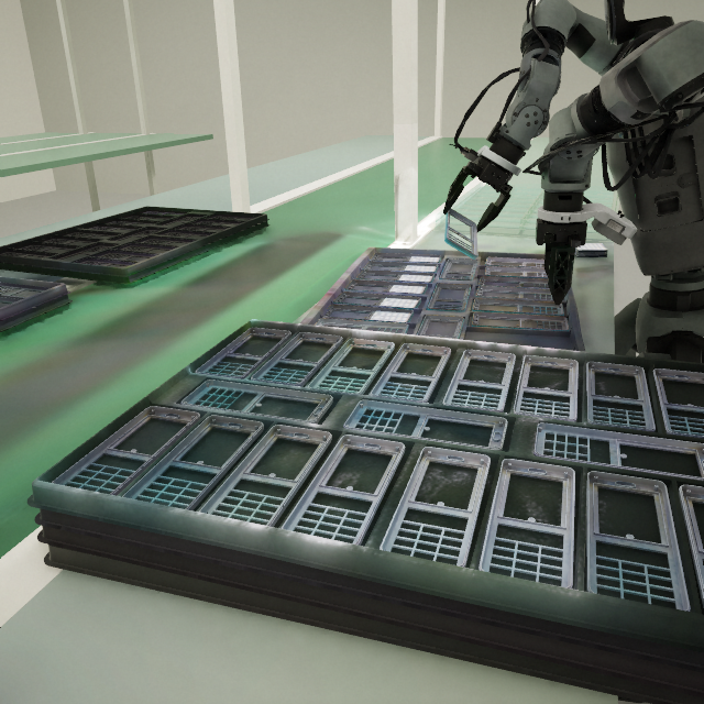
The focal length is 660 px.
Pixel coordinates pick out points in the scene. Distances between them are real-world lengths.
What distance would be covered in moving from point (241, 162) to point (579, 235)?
1.042 m

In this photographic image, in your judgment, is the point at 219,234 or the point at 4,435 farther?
the point at 219,234

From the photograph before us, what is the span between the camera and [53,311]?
1.054m

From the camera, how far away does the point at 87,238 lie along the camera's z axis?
55.41 inches

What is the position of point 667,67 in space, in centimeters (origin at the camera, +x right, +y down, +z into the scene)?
(30.8, -27.8, 64.5)

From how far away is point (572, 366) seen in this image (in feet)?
2.207

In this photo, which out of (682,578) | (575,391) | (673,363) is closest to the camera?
(682,578)

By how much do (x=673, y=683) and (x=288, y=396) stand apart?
1.239 ft

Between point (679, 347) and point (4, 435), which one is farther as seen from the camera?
point (679, 347)

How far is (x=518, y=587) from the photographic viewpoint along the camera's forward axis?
37.2 centimetres

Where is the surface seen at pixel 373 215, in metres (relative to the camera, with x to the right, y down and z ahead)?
(0.056, -0.356, 1.716)

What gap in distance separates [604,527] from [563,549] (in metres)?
0.043

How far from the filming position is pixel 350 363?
704mm

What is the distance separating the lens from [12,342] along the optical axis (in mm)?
934

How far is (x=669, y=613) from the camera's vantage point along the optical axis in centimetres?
35.1

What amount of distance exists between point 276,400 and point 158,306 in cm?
51.9

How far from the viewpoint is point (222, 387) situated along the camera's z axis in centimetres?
64.4

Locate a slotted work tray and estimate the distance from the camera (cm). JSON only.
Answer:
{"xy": [549, 337], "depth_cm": 88.7}
